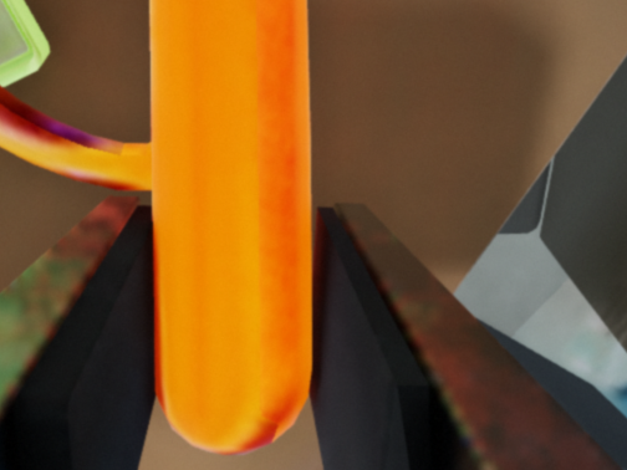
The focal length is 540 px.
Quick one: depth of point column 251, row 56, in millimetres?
51

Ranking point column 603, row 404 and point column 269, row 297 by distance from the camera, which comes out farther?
point column 603, row 404

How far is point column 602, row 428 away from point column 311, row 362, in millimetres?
890

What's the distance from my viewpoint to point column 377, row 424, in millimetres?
38

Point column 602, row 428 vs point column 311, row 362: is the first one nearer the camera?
No.

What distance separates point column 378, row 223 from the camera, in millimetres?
64

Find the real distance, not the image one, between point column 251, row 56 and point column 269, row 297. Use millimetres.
25

